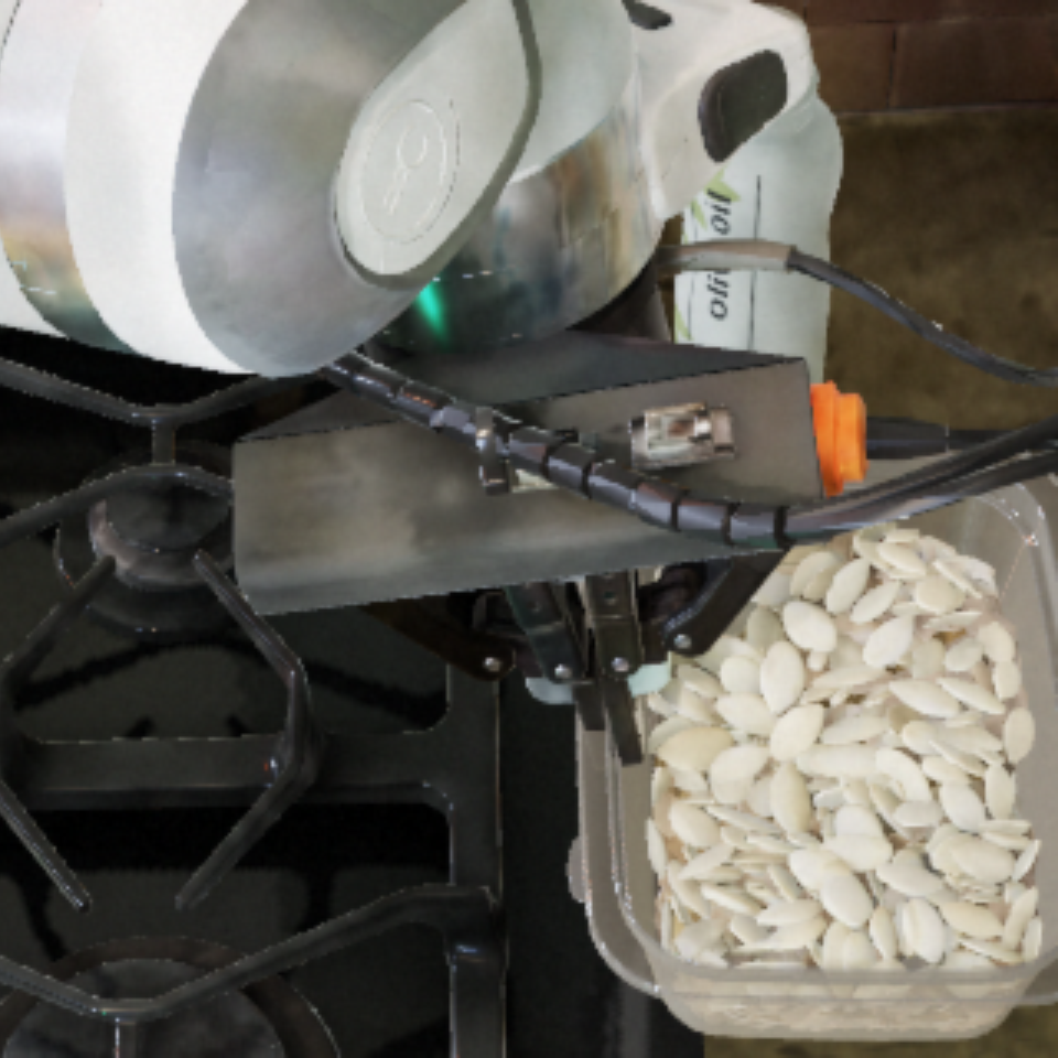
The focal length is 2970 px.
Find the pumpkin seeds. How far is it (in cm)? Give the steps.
Pixel: (861, 768)
Endpoints: (810, 762), (876, 762)
Apparent span = 876 - 810 = 66 px
Physical span ≈ 1.8 cm
Depth = focal length * physical span / apparent span = 2970 * 1.8 / 66 = 81.0 cm
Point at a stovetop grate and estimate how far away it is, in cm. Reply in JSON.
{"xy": [94, 778], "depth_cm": 97.9}
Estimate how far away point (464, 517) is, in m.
0.661
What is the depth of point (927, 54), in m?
1.136
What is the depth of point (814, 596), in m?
0.865
